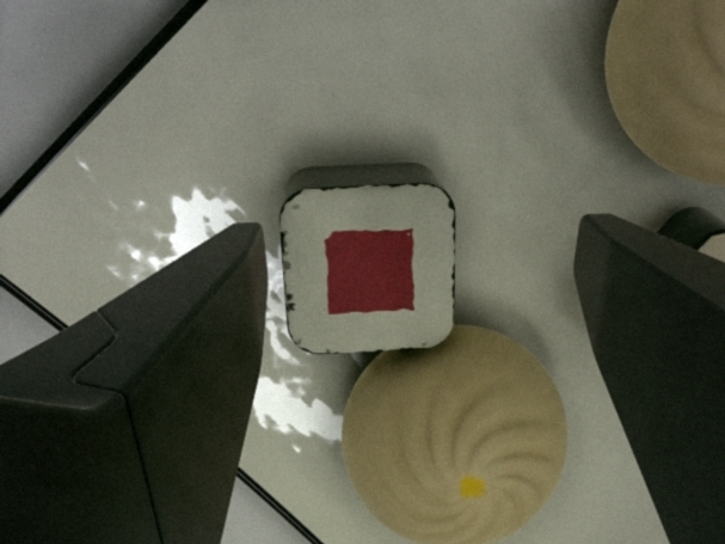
sensor-to-sushi at [376, 292] distance: 179 millimeters
fingertip-to-sushi at [376, 292] lateral offset: 6 millimeters to the left
shift to point the jaws at point [510, 524]: 28 millimeters to the right, 95 millimeters down
estimated depth of point [510, 524]: 188 millimeters
